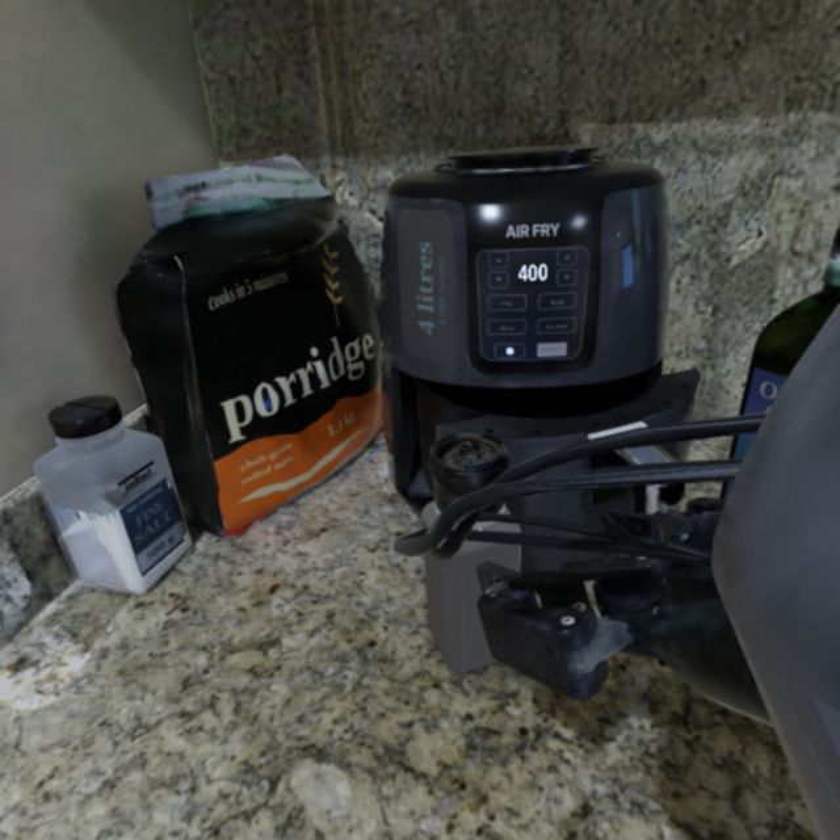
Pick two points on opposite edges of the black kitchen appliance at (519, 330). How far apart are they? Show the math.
Actual size ~ 24.4 cm
Endpoints: (380, 330), (666, 330)
Size in pixels = 666 - 380 = 286 px
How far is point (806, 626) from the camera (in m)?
0.04
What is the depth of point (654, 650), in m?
0.21
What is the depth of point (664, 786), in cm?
34.6
